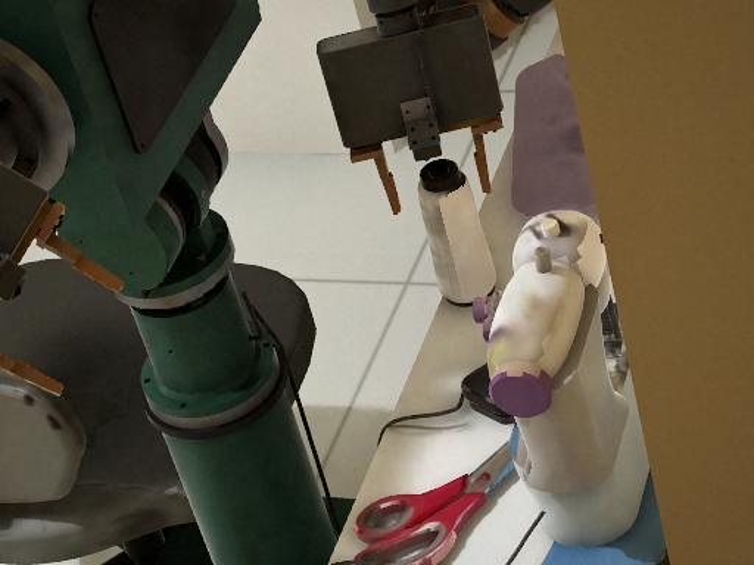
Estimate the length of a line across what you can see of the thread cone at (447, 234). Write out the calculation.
Actual size ≈ 4.8 cm
Endpoints: (428, 239), (481, 226)
Apparent size = √((481 - 428)² + (239 - 226)²) = 55 px
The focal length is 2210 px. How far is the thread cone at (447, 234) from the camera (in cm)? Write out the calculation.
Depth = focal length · actual size / apparent size = 2210 · 4.8 / 55 = 192.9 cm
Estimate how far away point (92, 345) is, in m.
2.69
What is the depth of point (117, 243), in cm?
197.4
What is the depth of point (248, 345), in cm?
213.4
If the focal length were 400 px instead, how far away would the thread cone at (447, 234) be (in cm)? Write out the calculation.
Depth = focal length · actual size / apparent size = 400 · 4.8 / 55 = 34.9 cm
